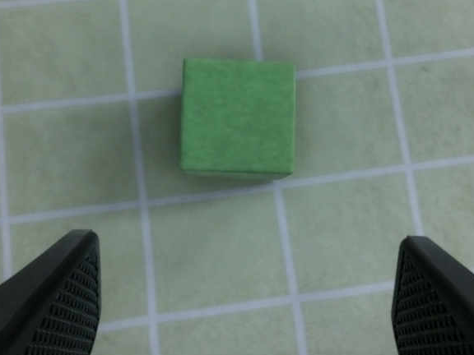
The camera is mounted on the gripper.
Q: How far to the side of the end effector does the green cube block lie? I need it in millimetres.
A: 5 mm right.
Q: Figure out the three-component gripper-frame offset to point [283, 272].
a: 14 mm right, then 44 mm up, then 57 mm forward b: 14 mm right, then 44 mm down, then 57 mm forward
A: b
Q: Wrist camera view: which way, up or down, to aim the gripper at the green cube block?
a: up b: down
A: a
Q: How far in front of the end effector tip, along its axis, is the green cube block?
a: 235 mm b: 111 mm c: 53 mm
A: c
